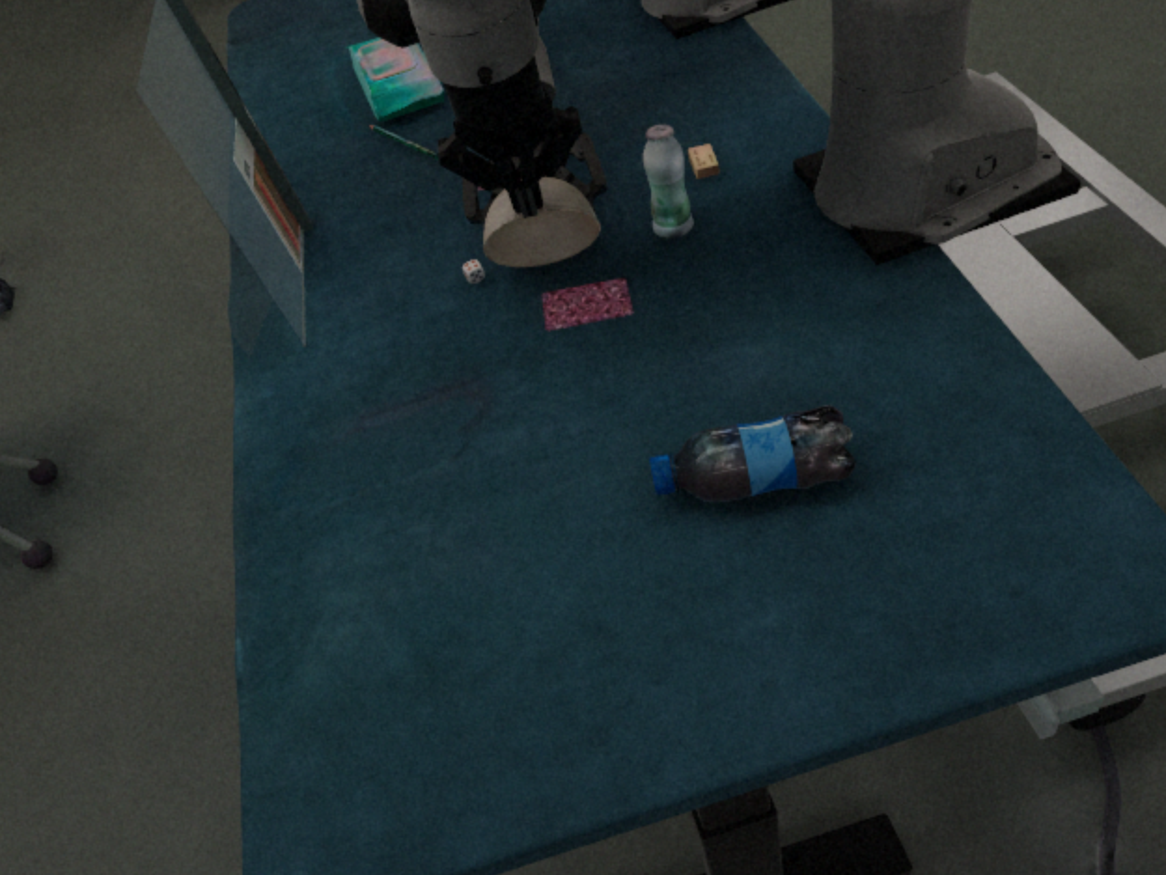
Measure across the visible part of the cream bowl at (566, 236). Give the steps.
Actual size ≈ 10.7 cm
Opposite edges: (483, 241), (591, 205)
Apparent size = √((591 - 483)² + (241 - 205)²) = 114 px
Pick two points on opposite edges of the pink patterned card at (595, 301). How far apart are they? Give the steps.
Actual size ≈ 8.6 cm
Opposite edges: (543, 312), (630, 295)
Apparent size = √((630 - 543)² + (312 - 295)²) = 89 px
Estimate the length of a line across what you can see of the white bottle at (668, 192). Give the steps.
Actual size ≈ 11.5 cm
Opposite edges: (658, 125), (675, 236)
Apparent size = √((675 - 658)² + (236 - 125)²) = 112 px
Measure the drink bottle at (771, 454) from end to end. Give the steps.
Actual size ≈ 13.3 cm
Opposite edges: (671, 475), (850, 439)
Apparent size = √((850 - 671)² + (475 - 439)²) = 183 px
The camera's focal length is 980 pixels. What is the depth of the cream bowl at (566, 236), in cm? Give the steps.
Depth = focal length · actual size / apparent size = 980 · 10.7 / 114 = 92.0 cm
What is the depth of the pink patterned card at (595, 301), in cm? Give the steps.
Depth = focal length · actual size / apparent size = 980 · 8.6 / 89 = 94.7 cm
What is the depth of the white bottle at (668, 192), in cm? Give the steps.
Depth = focal length · actual size / apparent size = 980 · 11.5 / 112 = 100.6 cm
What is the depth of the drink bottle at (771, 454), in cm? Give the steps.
Depth = focal length · actual size / apparent size = 980 · 13.3 / 183 = 71.2 cm
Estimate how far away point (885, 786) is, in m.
1.284
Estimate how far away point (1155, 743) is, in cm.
125.1
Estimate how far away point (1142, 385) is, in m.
1.404
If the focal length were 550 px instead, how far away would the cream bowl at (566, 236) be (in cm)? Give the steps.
Depth = focal length · actual size / apparent size = 550 · 10.7 / 114 = 51.6 cm
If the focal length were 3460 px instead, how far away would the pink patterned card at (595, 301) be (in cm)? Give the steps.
Depth = focal length · actual size / apparent size = 3460 · 8.6 / 89 = 334.3 cm
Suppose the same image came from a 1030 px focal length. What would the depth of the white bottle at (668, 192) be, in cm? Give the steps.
Depth = focal length · actual size / apparent size = 1030 · 11.5 / 112 = 105.8 cm
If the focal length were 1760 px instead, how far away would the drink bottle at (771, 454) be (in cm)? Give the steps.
Depth = focal length · actual size / apparent size = 1760 · 13.3 / 183 = 127.9 cm
